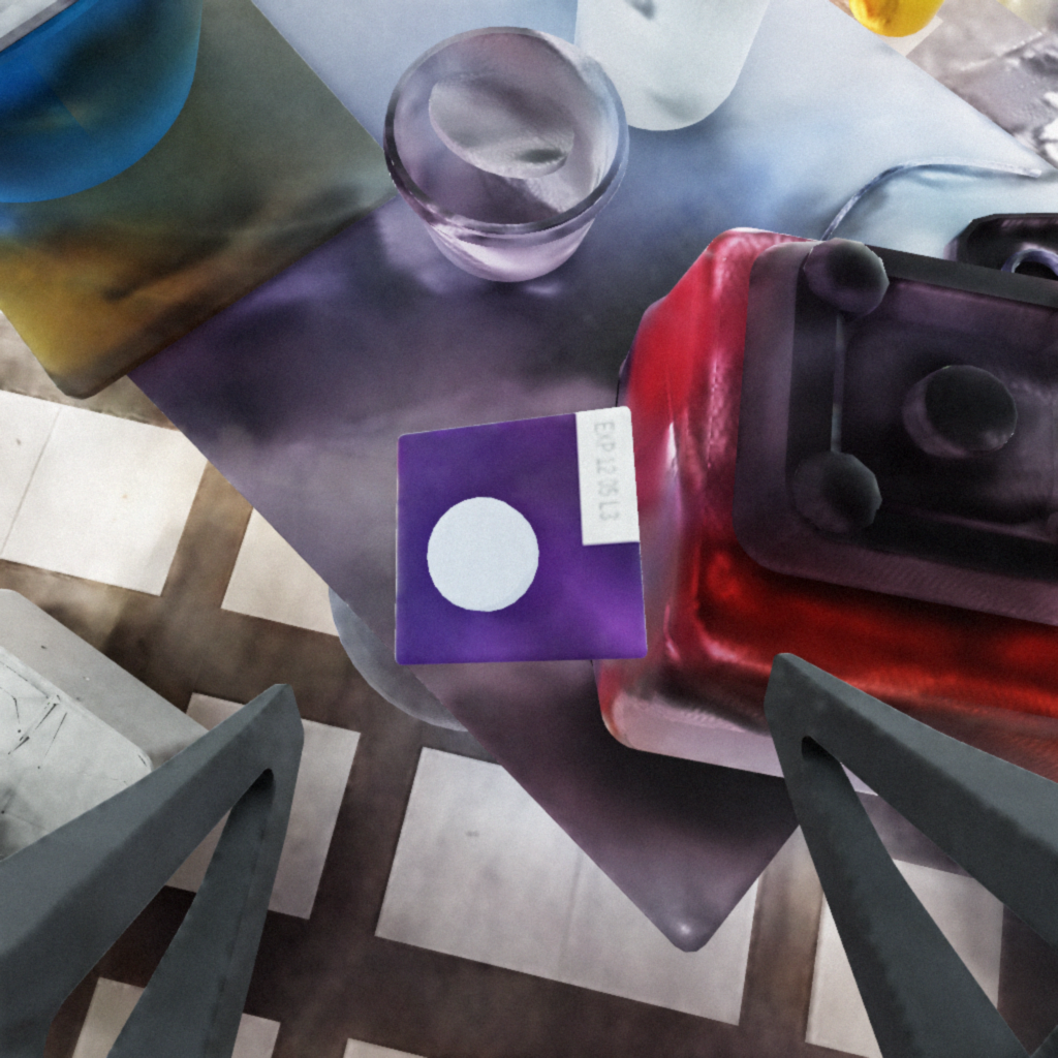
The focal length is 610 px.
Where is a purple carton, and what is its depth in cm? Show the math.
Position in the image: (558, 475)
Edge pixels: (396, 539), (639, 532)
Apparent size = sqrt((639 - 396)^2 + (539 - 532)^2) = 243 px
Real size ≈ 7.5 cm
Depth = focal length * real size / apparent size = 610 * 7.5 / 243 = 18.8 cm
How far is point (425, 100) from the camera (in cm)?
38.7
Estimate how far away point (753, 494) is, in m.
0.210
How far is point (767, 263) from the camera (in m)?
0.227
